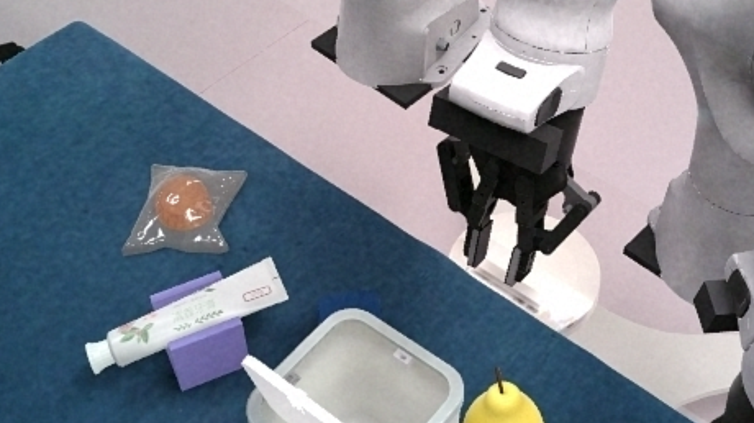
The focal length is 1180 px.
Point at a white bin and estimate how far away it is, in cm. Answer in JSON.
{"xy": [372, 400], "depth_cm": 111.3}
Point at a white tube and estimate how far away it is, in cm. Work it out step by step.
Position in the image: (263, 289)
Edges: (110, 351), (280, 277)
Apparent size = sqrt((280 - 110)^2 + (351 - 277)^2) = 185 px
Actual size: about 17.5 cm
Depth = focal length * actual size / apparent size = 1180 * 17.5 / 185 = 111.6 cm
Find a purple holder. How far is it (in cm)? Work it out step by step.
Position in the image: (207, 345)
Edges: (174, 367), (245, 340)
Apparent size = sqrt((245 - 174)^2 + (367 - 340)^2) = 76 px
Actual size: about 7.2 cm
Depth = focal length * actual size / apparent size = 1180 * 7.2 / 76 = 111.8 cm
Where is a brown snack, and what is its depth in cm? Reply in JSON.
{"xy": [182, 225], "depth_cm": 129.1}
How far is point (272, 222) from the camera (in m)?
1.321
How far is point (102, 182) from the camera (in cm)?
136.2
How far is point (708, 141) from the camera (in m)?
1.120
